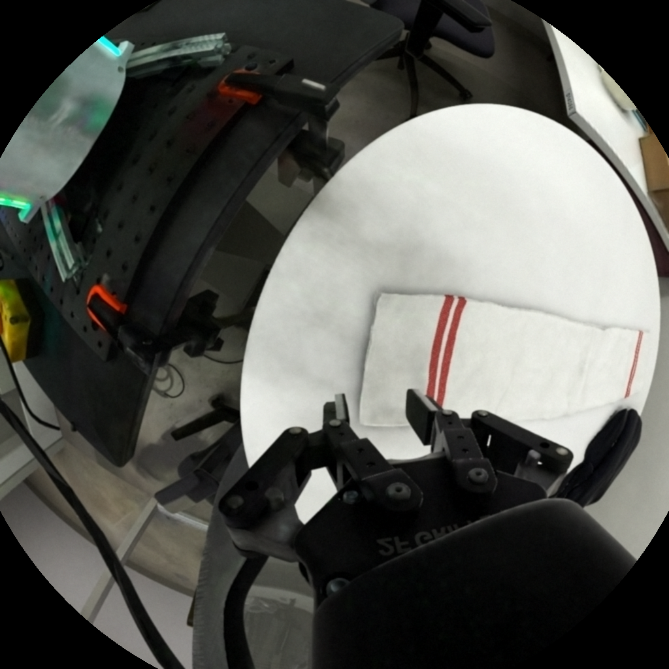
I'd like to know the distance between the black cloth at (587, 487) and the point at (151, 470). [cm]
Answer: About 189.2 cm apart.
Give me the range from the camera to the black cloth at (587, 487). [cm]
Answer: That's 28.7 cm.
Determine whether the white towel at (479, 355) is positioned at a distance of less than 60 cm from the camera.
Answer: yes
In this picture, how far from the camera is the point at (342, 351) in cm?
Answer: Maybe 24.6 cm.
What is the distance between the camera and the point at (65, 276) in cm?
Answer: I'd say 13.3 cm.
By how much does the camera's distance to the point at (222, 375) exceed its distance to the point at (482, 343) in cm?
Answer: My estimate is 78.2 cm.
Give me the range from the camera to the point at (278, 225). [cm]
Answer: 80.9 cm, roughly.
